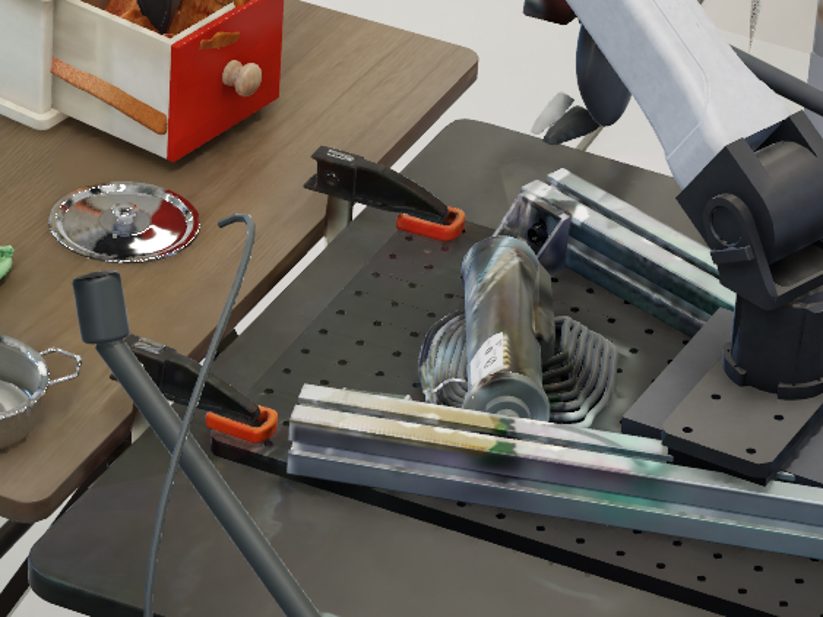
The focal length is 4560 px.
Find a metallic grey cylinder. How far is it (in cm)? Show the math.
Pixel: (515, 319)
Endpoints: (446, 316), (610, 342)
Apparent size = √((610 - 446)² + (342 - 316)²) = 166 px
Actual size ≈ 10.4 cm
Depth = focal length × actual size / apparent size = 4560 × 10.4 / 166 = 285.7 cm
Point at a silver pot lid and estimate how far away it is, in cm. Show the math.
Pixel: (142, 215)
Endpoints: (48, 222), (199, 222)
Apparent size = 199 - 48 = 151 px
Actual size ≈ 9.8 cm
Depth = focal length × actual size / apparent size = 4560 × 9.8 / 151 = 295.9 cm
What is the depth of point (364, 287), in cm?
286.5
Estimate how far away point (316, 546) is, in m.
2.64
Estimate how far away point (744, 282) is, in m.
2.63
